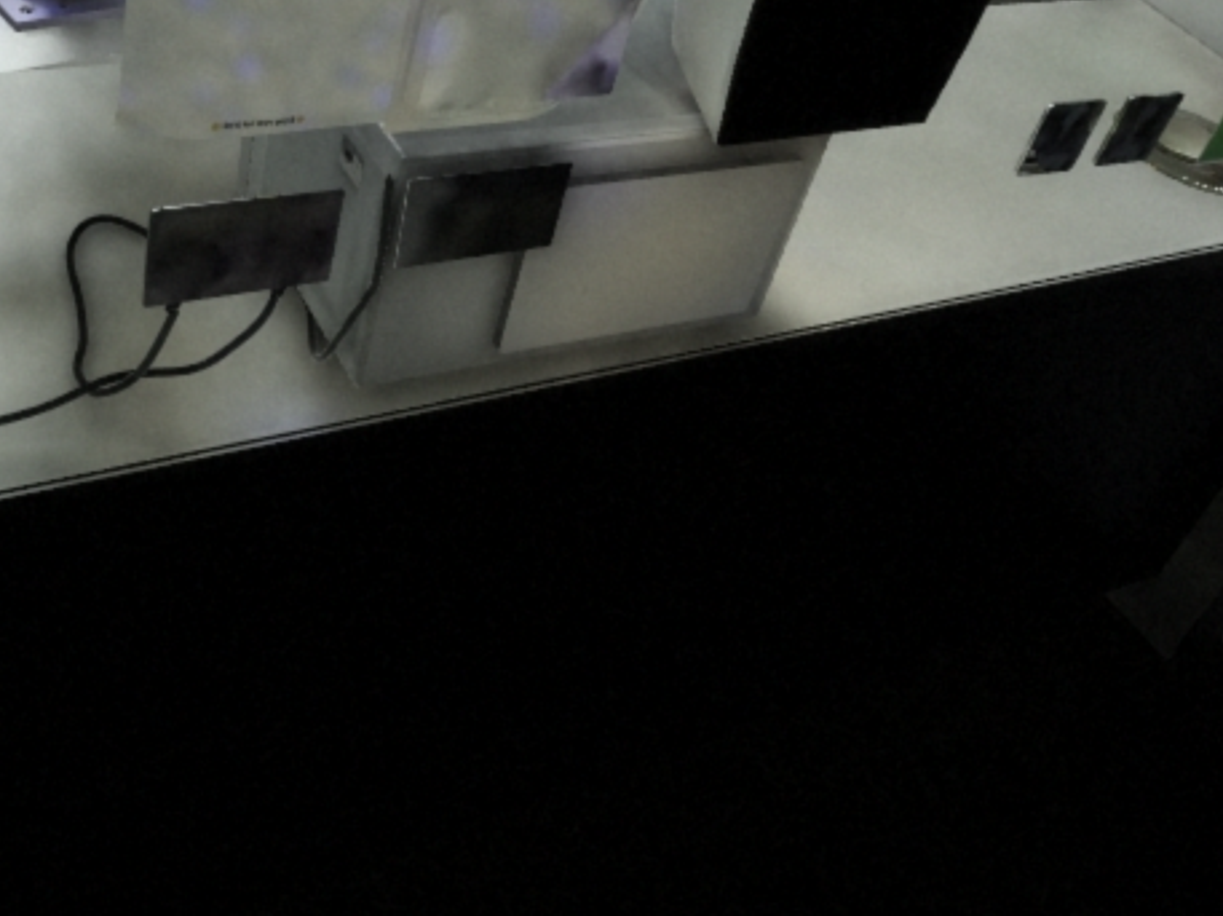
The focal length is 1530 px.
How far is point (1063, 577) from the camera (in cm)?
239.7
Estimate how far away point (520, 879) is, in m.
2.03
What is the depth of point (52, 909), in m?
1.57
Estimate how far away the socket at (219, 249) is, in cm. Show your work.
Real size ≈ 14.4 cm
Endpoints: (144, 258), (336, 236)
Size in the image = √((336 − 144)² + (258 − 236)²) = 193 px
Depth = focal length × real size / size in the image = 1530 × 14.4 / 193 = 114.2 cm
